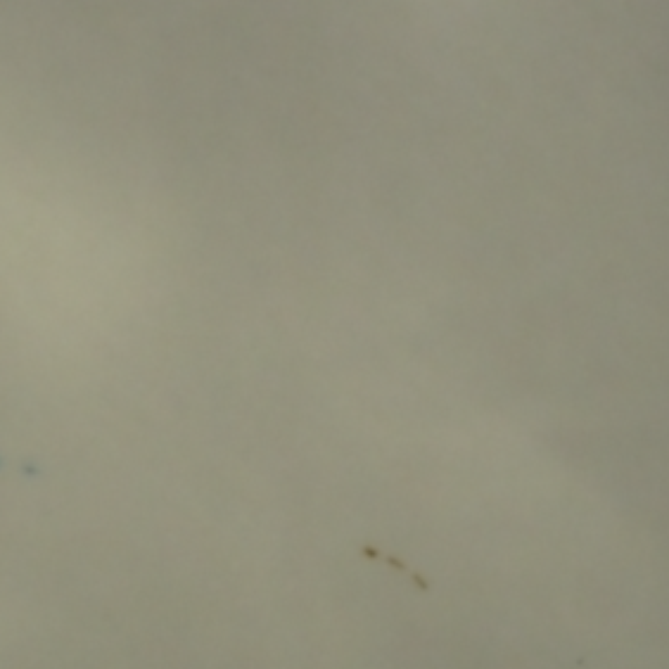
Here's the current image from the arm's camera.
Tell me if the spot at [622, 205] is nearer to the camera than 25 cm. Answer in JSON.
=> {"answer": true}
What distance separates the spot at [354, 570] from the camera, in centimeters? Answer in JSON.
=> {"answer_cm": 17}
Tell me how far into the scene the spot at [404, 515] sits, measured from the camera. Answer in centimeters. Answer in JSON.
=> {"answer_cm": 17}
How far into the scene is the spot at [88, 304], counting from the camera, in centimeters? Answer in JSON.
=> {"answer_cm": 16}
